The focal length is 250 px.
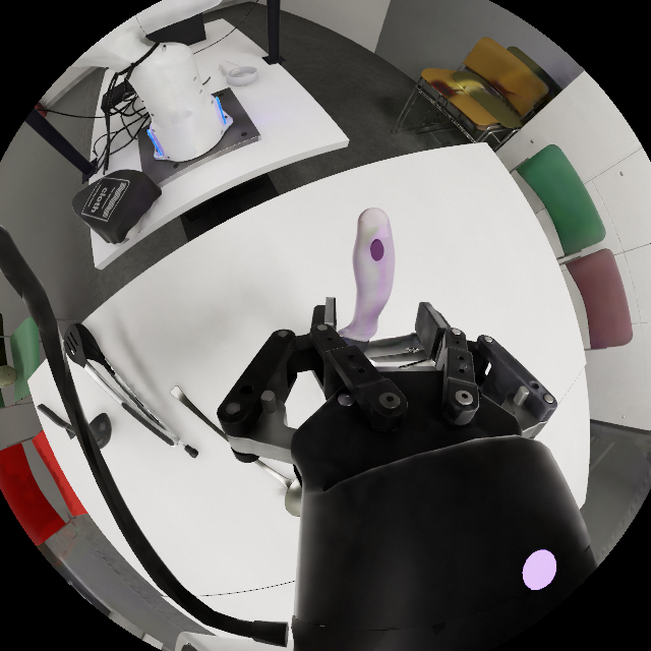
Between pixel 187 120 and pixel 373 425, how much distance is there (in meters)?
0.520

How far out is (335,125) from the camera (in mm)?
433

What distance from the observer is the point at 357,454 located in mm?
64

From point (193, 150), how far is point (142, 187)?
0.126 meters

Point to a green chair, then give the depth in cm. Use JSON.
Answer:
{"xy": [571, 220], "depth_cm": 66.5}

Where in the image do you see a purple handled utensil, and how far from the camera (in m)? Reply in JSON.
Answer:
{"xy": [379, 246], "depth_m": 0.142}

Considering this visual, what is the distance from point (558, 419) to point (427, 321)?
730 mm

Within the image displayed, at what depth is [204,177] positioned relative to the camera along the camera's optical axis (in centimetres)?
39.5

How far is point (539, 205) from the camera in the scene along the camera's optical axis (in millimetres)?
925

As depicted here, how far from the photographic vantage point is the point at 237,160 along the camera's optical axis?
0.404 meters

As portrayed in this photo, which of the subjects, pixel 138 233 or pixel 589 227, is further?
pixel 589 227

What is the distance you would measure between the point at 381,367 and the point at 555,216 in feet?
4.428

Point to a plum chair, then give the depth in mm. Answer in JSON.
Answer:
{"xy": [598, 280], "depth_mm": 619}

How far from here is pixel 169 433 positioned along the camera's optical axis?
355 mm

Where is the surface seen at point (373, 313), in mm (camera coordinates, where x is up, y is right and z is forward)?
(9, 38, 196)

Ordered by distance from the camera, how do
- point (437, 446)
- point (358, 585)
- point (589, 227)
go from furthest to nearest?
1. point (589, 227)
2. point (437, 446)
3. point (358, 585)

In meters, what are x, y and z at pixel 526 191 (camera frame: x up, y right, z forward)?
(0.758, 1.138, 0.954)

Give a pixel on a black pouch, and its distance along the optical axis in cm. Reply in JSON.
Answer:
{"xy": [114, 195], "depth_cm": 30.1}

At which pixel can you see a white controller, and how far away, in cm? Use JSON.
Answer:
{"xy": [230, 80], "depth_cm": 39.5}

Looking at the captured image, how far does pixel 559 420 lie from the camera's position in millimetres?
457

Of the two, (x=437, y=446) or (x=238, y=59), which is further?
(x=238, y=59)

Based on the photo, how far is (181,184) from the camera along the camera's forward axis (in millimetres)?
389
